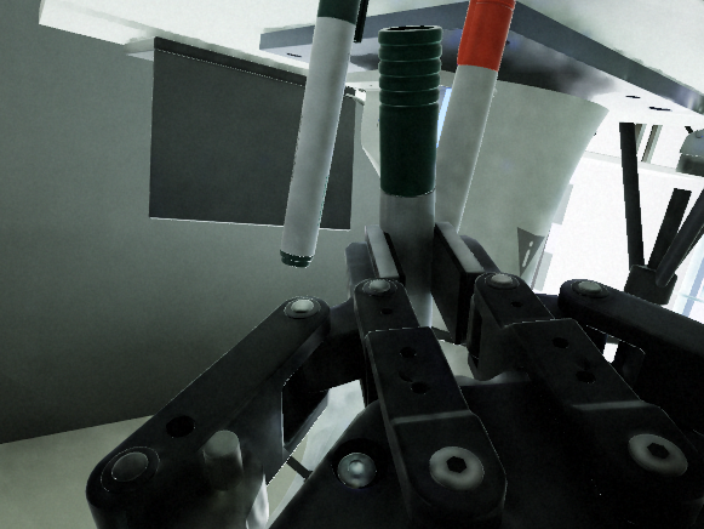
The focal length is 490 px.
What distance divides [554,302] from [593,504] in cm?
5.8

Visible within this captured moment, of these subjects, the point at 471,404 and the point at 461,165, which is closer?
the point at 471,404

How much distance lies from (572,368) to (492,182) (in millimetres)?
271

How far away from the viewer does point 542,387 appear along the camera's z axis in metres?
0.082

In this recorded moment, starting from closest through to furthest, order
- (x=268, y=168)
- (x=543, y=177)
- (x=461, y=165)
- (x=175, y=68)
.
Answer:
(x=461, y=165), (x=543, y=177), (x=175, y=68), (x=268, y=168)

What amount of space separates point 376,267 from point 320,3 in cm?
13.7

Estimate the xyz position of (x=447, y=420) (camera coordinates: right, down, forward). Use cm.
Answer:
(1.3, 2.1, 6.7)

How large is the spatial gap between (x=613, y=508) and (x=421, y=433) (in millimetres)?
26

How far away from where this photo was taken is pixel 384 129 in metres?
0.132

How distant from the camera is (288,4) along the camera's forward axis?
34.0 cm

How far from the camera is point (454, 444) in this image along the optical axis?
2.51 inches

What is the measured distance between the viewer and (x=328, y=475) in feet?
0.235

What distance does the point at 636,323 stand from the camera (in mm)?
101

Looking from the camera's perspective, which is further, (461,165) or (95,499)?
(461,165)

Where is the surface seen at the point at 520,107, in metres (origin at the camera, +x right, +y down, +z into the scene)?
(0.108, -0.100, 0.315)

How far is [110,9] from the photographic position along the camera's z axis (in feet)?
1.660

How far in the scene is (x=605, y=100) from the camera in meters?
0.398
